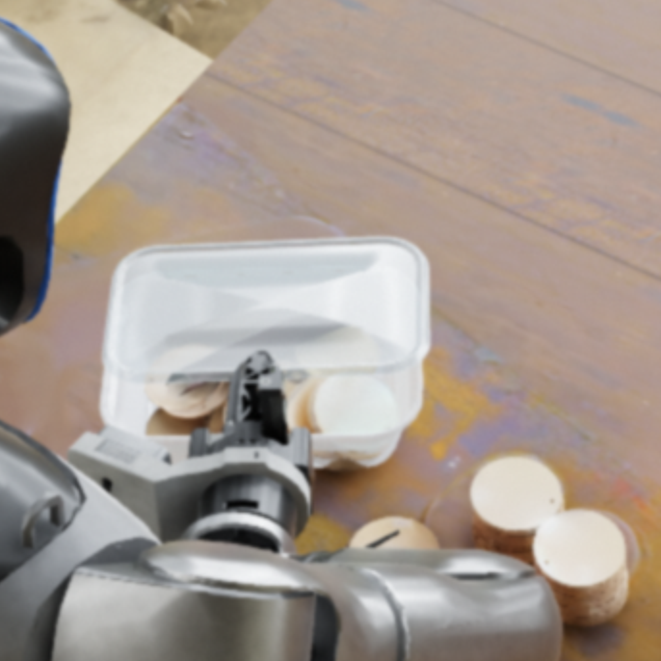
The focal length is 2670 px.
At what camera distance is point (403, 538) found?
1441 mm

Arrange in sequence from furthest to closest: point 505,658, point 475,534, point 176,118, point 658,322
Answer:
point 176,118, point 658,322, point 475,534, point 505,658

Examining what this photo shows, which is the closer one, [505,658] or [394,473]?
[505,658]

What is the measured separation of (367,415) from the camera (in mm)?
1473

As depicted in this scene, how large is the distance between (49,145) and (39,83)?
2.2cm

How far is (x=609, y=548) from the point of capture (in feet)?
4.58

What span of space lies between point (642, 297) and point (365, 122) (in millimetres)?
221

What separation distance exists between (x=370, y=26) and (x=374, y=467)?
0.35 meters

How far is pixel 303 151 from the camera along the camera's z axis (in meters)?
1.65

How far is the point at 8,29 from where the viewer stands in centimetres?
95.7

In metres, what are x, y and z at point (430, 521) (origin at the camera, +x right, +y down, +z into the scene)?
(0.055, 0.104, 1.460)

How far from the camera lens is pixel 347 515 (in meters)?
1.47

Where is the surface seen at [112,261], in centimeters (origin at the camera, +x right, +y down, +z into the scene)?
(-13.0, -4.2, 159.8)

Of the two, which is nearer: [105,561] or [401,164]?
[105,561]

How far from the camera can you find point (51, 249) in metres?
0.97

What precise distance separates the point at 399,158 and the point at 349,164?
0.03m

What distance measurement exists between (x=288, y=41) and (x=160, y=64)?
1073mm

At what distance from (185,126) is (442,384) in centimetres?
26.4

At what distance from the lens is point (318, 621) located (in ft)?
3.40

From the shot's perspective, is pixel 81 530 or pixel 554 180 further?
pixel 554 180

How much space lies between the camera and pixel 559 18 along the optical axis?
5.591 ft

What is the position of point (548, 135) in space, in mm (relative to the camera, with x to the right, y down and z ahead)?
(133, -119, 1639)

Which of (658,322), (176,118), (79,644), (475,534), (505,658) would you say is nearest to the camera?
(79,644)
